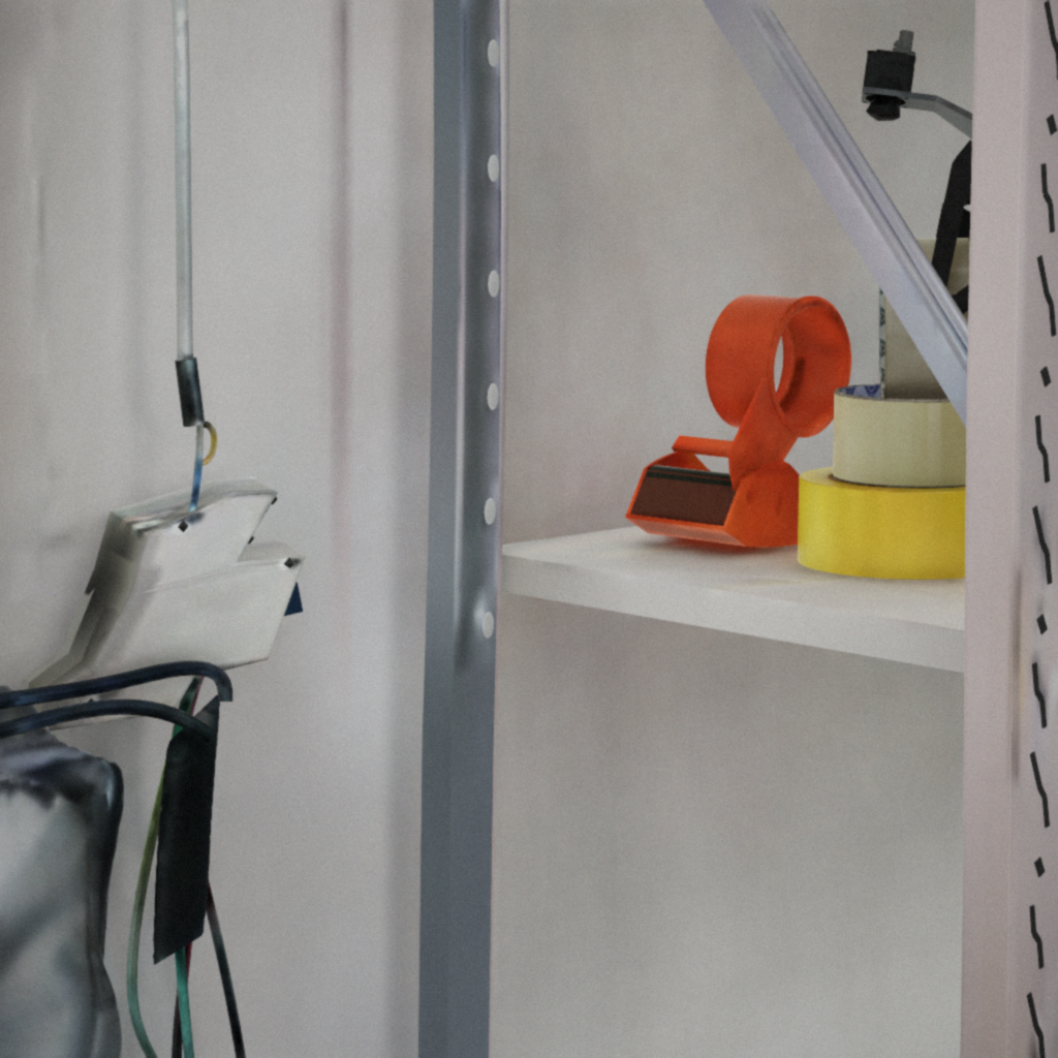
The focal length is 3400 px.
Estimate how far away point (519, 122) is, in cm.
184.6
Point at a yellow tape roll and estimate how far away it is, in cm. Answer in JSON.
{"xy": [881, 548], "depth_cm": 172.8}
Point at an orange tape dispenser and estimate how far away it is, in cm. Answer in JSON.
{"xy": [753, 505], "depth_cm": 180.7}
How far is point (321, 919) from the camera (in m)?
1.807
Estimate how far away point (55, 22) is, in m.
1.620
